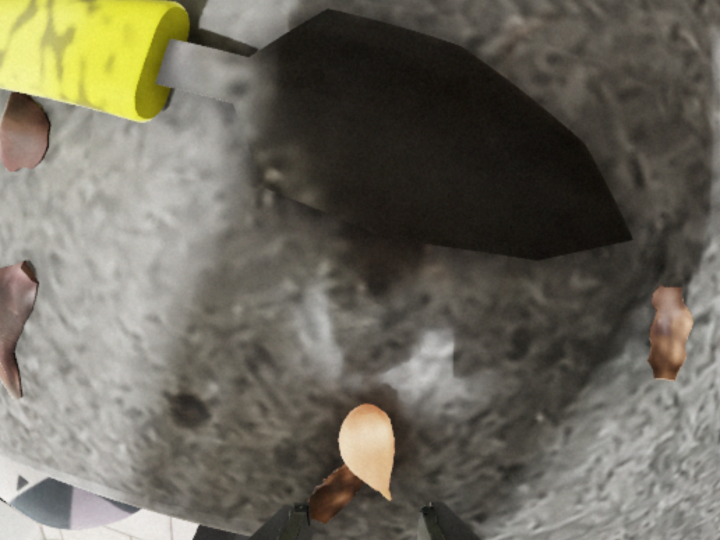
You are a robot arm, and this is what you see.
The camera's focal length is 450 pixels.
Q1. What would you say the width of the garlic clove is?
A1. 0.014 meters

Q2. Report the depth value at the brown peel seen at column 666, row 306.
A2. 0.105 meters

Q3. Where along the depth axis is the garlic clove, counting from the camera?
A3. 0.108 meters

